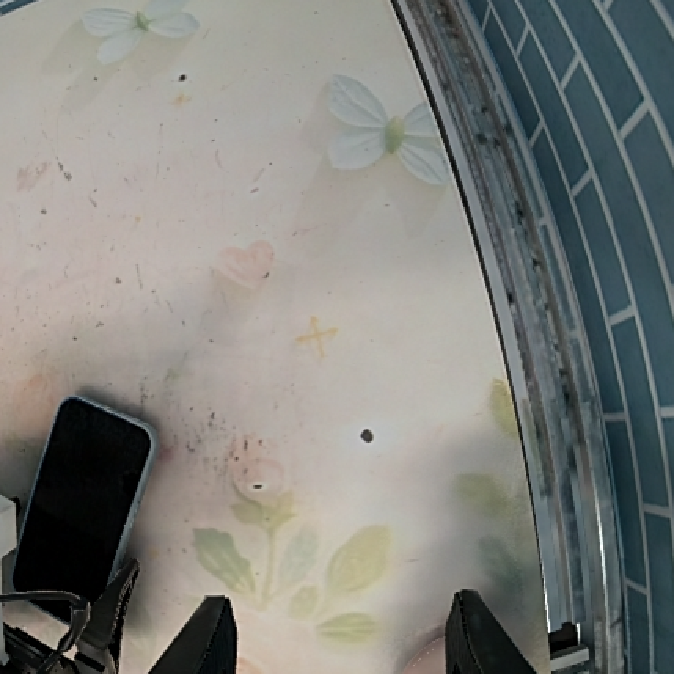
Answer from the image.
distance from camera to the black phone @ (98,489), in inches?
11.8 inches
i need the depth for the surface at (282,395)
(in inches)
12.7 inches
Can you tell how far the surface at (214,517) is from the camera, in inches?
12.2 inches
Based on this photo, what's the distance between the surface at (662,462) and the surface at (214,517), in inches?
10.8 inches
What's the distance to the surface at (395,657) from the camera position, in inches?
11.5 inches
